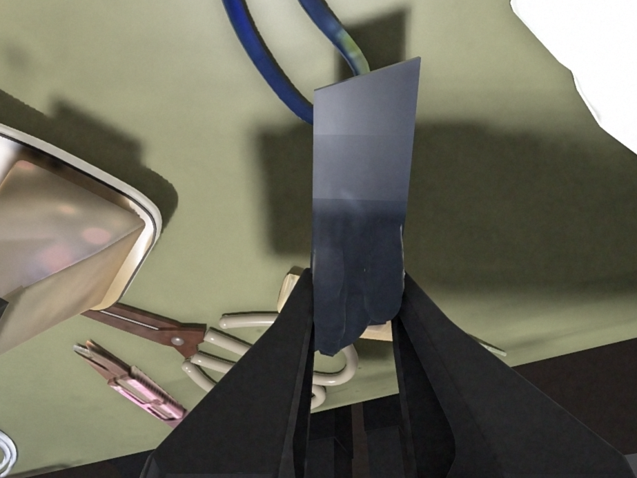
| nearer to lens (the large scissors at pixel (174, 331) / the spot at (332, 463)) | large scissors at pixel (174, 331) |
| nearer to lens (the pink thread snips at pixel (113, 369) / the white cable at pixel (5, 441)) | pink thread snips |
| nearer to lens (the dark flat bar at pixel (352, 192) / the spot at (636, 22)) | dark flat bar at pixel (352, 192) |
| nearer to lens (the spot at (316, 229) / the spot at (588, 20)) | spot at (316, 229) |
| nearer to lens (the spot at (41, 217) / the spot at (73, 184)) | spot at (41, 217) |
